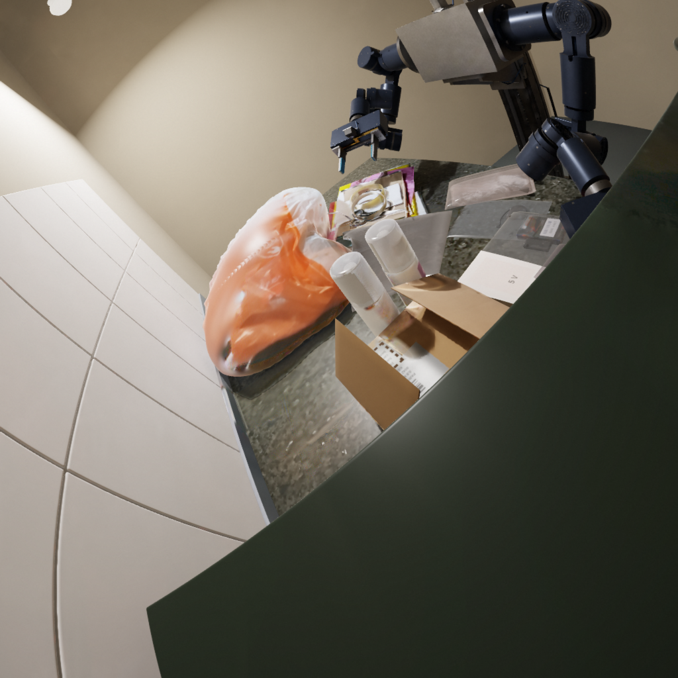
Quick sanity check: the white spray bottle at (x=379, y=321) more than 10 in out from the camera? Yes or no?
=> Yes
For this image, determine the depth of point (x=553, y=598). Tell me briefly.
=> That's 3.5 in.
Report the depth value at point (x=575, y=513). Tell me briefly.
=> Depth: 4.1 in.
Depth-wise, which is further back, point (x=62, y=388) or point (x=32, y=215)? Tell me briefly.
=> Point (x=32, y=215), it's more distant.
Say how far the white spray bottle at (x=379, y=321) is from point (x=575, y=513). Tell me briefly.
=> The distance is about 15.8 in.
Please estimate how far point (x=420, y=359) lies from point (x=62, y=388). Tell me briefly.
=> That's roughly 16.7 in.
